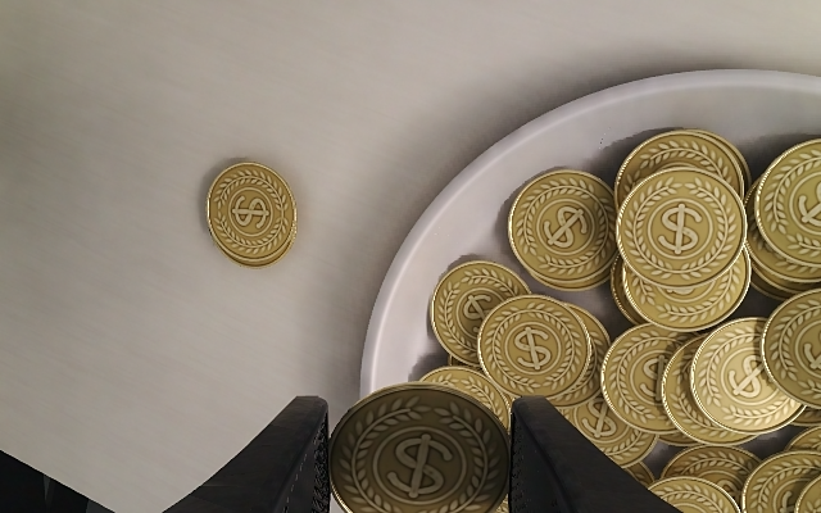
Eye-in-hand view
Tell me which way, left or right, the TCP should go for the shiny gold coin located at (724, 354).
(A) left
(B) right
B
Side of the gold coin located at (255, 208) with respect to the end effector: left or right?
(A) left
(B) right
A
